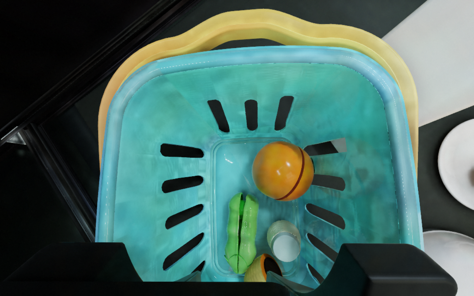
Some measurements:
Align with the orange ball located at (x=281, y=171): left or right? Right.
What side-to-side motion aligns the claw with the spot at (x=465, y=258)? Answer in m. Right by 0.198 m.
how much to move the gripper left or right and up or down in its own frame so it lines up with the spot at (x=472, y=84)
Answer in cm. Right by 14.7 cm, then up by 13.1 cm.
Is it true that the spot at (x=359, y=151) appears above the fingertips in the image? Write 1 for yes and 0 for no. 1.
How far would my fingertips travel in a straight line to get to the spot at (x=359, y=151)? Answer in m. 0.124 m.
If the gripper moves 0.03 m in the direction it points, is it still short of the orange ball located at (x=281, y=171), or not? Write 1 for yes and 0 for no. 1
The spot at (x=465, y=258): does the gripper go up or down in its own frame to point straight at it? Down.
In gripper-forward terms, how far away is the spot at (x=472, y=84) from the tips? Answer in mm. 18 mm.
